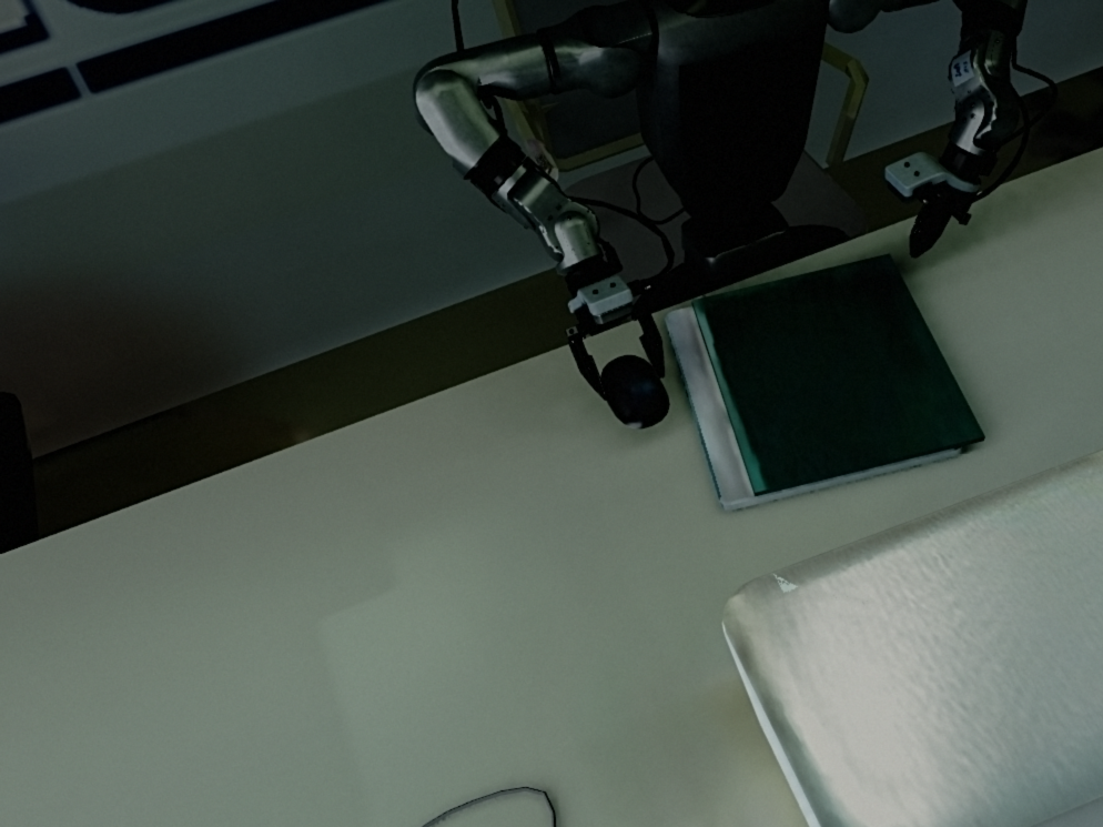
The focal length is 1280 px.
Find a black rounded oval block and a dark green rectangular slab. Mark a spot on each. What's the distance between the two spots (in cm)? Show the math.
Black rounded oval block: at (631, 401), depth ~ 140.2 cm
Dark green rectangular slab: at (778, 357), depth ~ 147.6 cm
Difference in the image plane ~ 17.4 cm
Depth difference = 147.6 - 140.2 = 7.4 cm
Distance = sqrt(difference in the image plane**2 + depth difference**2) = sqrt(17.4**2 + 7.4**2) = 18.9 cm
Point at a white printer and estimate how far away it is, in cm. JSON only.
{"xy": [1049, 749], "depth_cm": 95.1}
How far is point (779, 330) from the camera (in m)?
1.509
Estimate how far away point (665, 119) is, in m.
1.455
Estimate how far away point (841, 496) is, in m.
1.351
